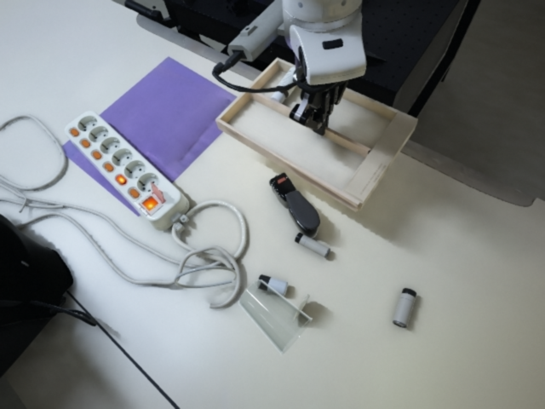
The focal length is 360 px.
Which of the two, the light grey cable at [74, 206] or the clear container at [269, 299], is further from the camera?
The light grey cable

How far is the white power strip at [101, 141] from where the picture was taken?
69.8 centimeters

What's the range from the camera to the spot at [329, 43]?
37.5 centimeters

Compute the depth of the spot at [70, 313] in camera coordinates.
51.8 centimeters

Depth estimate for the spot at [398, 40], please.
77.2 centimeters

